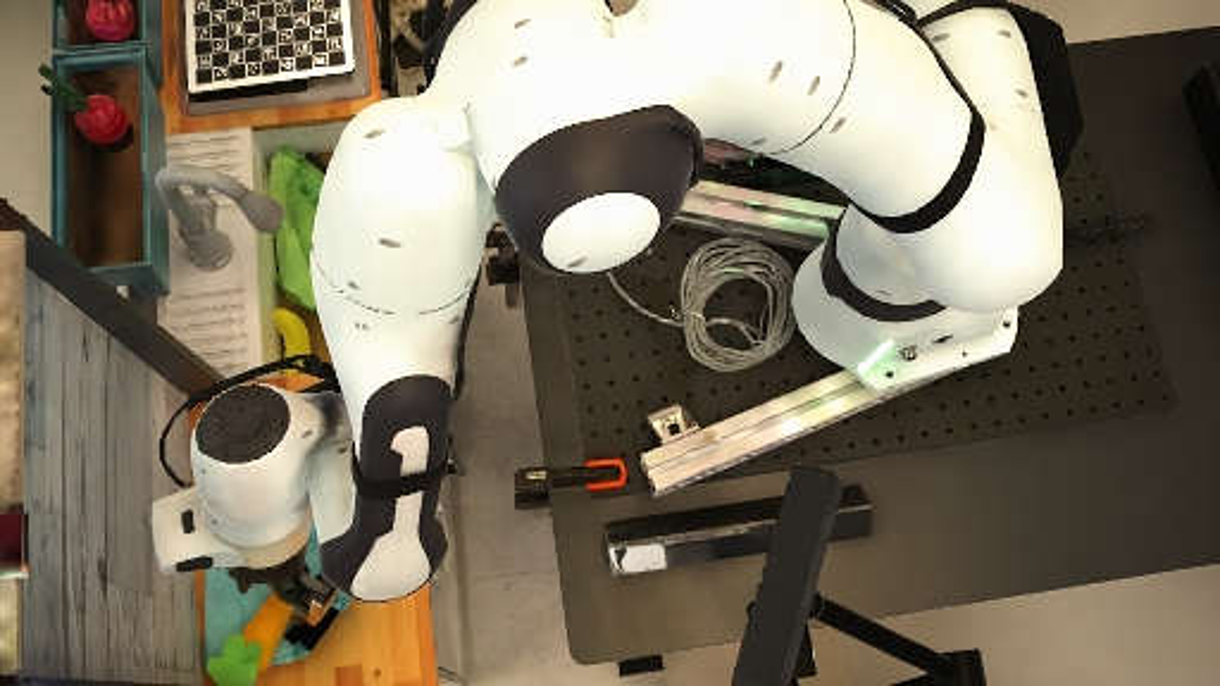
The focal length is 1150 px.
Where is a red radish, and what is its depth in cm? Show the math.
Position in the image: (108, 115)
Edges: (40, 87), (126, 131)
Size in pixels = √((126 − 40)² + (131 − 87)²) = 97 px
Physical size ≈ 9.8 cm
Depth = focal length × physical size / size in pixels = 1150 × 9.8 / 97 = 116.2 cm
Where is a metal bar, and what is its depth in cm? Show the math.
Position in the image: (687, 539)
Edges: (693, 509), (701, 561)
Size in pixels = √((701 − 693)² + (561 − 509)²) = 53 px
Physical size ≈ 5.1 cm
Depth = focal length × physical size / size in pixels = 1150 × 5.1 / 53 = 110.7 cm
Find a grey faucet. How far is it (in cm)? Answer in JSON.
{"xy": [167, 177], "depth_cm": 115.8}
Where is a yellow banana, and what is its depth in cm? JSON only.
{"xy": [287, 320], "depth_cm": 140.3}
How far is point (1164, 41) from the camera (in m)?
1.329
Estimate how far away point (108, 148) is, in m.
1.271
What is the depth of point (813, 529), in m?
0.834
